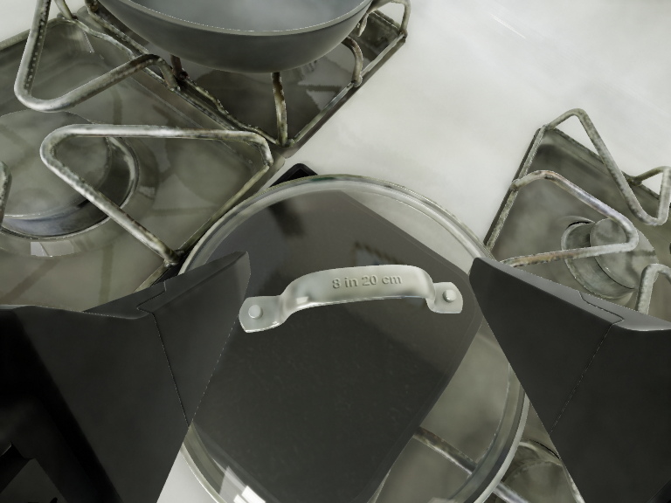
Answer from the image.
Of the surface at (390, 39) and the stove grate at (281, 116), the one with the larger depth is the surface at (390, 39).
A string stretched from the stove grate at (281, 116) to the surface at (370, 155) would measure 8.2 centimetres.
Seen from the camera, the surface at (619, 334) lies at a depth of 5.9 centimetres.
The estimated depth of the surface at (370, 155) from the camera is 25.0 centimetres.
